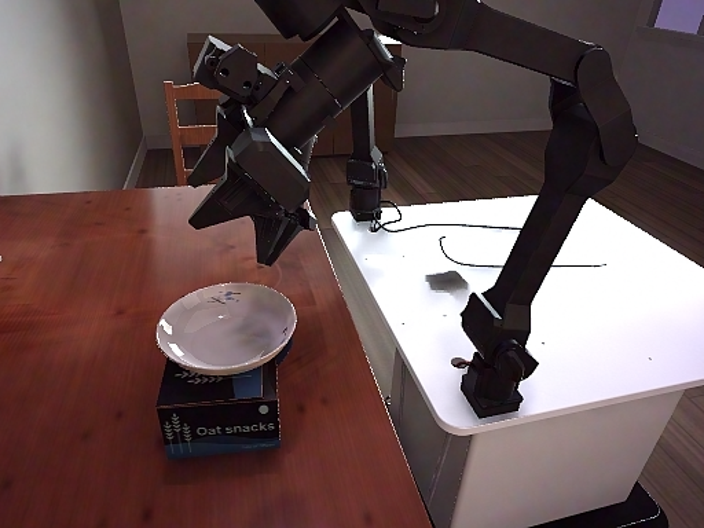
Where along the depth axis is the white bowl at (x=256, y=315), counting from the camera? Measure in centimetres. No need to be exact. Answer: 71
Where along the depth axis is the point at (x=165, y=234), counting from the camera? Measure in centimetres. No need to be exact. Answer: 111
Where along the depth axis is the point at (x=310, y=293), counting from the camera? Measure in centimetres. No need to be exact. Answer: 94
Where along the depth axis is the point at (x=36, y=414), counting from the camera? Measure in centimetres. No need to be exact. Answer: 67
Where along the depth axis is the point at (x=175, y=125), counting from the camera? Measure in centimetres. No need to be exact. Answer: 169
